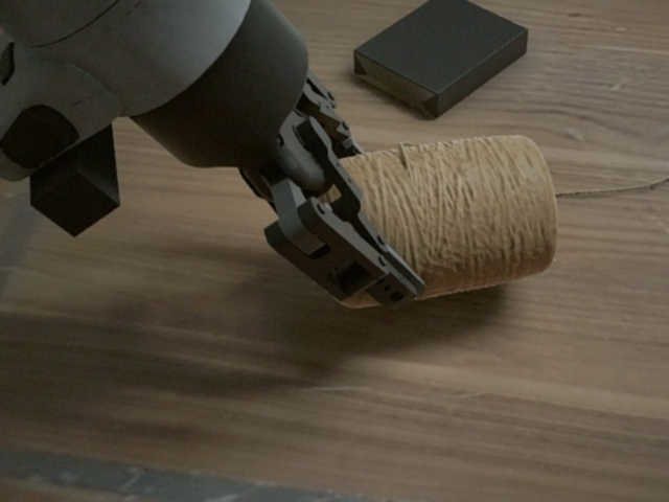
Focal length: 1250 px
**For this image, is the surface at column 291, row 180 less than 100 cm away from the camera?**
Yep

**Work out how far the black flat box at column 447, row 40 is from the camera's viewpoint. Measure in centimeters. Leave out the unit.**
76.7

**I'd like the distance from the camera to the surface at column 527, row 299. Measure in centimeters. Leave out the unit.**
63.8

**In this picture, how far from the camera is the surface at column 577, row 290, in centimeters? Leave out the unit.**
64.1

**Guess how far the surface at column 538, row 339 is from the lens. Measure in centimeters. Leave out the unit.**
61.8

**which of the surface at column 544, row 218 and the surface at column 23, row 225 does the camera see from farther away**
surface at column 23, row 225

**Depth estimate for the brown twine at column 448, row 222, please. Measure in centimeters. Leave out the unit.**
57.3

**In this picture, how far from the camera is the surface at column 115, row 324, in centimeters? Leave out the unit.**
63.5

